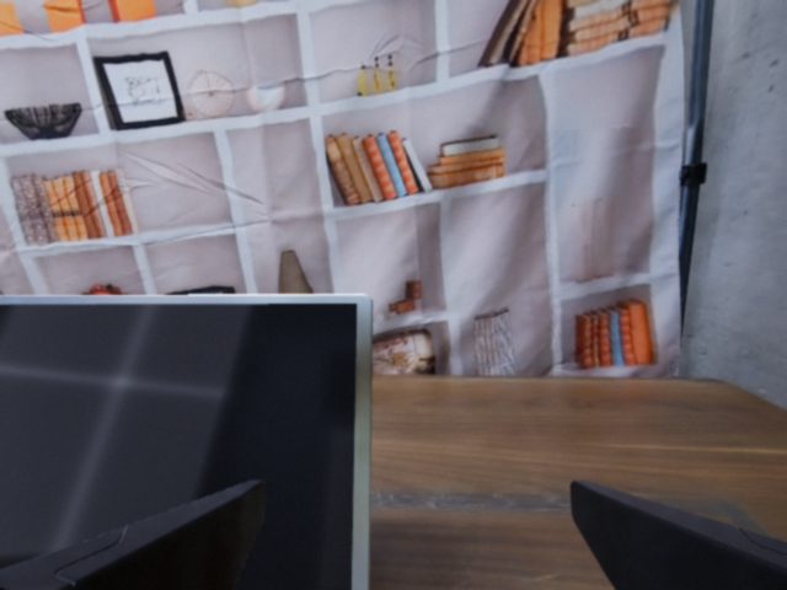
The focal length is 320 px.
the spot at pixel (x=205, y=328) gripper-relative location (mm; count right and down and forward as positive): [-106, -49, 75]
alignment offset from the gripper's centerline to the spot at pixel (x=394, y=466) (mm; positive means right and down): [-6, 104]
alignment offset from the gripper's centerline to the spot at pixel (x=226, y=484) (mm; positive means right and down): [-89, 28]
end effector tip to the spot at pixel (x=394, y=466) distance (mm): 300
